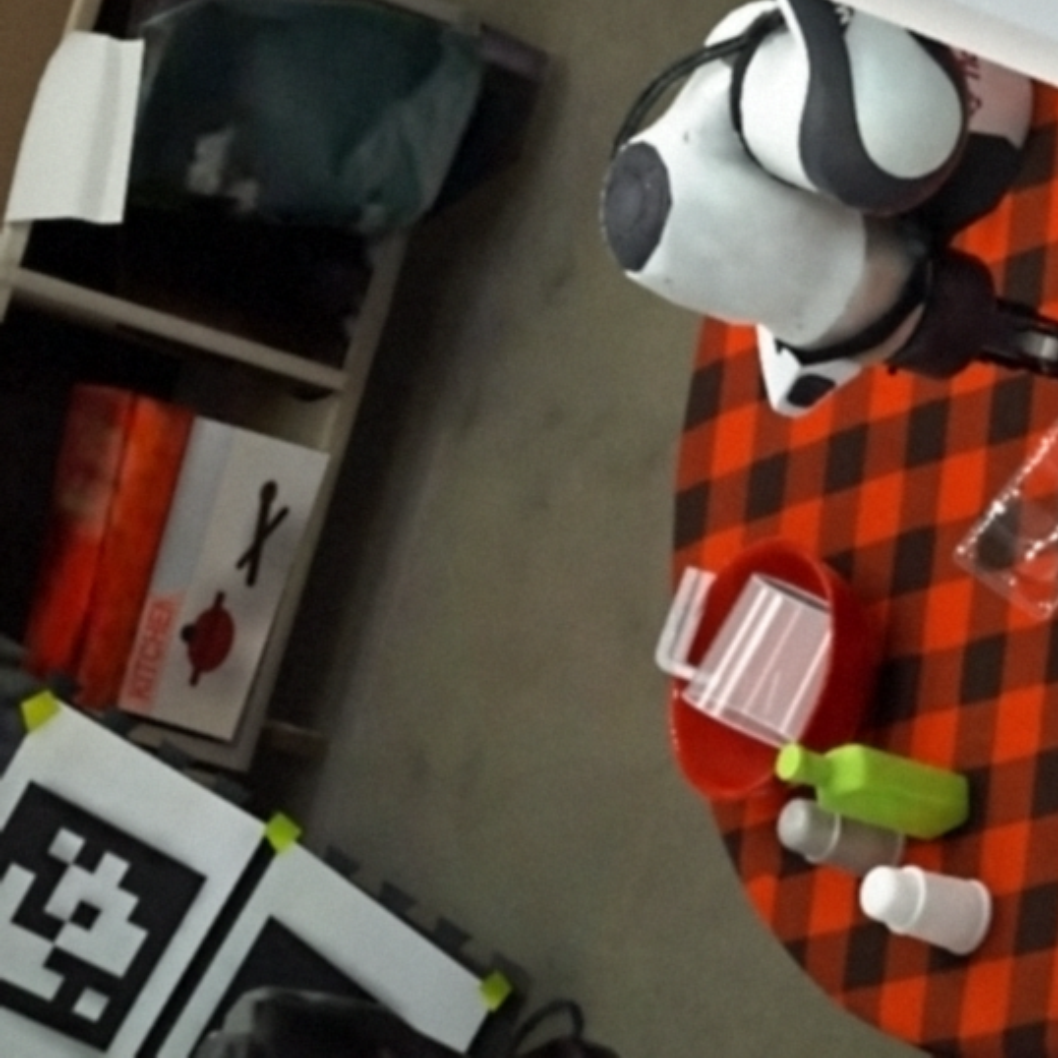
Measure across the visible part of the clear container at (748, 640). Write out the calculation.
Real size ≈ 9.4 cm
Opposite edges: (719, 719), (772, 578)
Apparent size = √((772 - 719)² + (719 - 578)²) = 151 px
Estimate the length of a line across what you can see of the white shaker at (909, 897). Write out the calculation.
Real size ≈ 7.8 cm
Opposite edges: (864, 883), (989, 924)
Apparent size = √((989 - 864)² + (924 - 883)²) = 132 px
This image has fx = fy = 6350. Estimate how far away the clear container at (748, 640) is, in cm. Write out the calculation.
Depth = focal length · real size / apparent size = 6350 · 9.4 / 151 = 395.3 cm
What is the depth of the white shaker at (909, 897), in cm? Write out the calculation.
Depth = focal length · real size / apparent size = 6350 · 7.8 / 132 = 375.2 cm
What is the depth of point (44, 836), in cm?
536.1
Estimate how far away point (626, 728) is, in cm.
538.9
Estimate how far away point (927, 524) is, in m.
3.84
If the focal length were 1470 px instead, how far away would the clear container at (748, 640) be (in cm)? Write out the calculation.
Depth = focal length · real size / apparent size = 1470 · 9.4 / 151 = 91.5 cm
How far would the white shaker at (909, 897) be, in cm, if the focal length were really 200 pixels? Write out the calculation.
Depth = focal length · real size / apparent size = 200 · 7.8 / 132 = 11.8 cm
